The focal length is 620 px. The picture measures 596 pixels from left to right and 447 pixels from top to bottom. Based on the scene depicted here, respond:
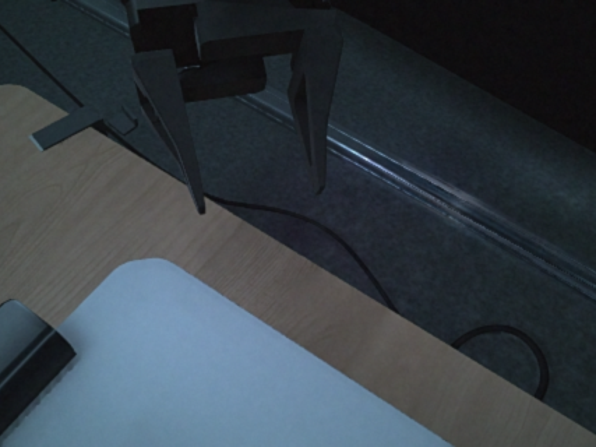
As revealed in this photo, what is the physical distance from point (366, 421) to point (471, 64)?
107.7cm

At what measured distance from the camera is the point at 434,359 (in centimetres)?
40.6

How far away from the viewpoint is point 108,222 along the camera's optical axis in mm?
445

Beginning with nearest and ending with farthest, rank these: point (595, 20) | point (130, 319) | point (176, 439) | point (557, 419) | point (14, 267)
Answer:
point (176, 439) → point (130, 319) → point (557, 419) → point (14, 267) → point (595, 20)

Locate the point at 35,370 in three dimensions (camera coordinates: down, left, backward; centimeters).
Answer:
(5.4, 9.6, -22.3)

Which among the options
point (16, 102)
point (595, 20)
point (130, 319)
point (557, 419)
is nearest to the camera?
point (130, 319)

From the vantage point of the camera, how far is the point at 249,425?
22.9 centimetres

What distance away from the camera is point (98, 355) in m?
0.239

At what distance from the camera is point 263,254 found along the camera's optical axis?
0.440 m

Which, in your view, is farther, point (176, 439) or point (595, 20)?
point (595, 20)

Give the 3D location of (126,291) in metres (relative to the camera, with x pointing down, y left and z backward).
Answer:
(0.028, 0.072, -0.256)

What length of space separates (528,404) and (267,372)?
227 mm

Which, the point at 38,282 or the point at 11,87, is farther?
the point at 11,87

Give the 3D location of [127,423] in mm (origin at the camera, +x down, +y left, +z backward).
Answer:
(74, 63, -226)

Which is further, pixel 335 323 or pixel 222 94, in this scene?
pixel 335 323

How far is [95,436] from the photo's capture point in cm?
22.2

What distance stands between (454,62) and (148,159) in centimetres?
62.9

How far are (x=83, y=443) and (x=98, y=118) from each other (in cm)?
33.3

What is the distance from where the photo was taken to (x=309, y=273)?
1.428 ft

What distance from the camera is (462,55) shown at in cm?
119.0

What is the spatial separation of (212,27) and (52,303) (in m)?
0.221

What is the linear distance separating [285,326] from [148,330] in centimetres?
17.4

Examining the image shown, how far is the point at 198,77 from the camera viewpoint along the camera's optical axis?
13.41 inches
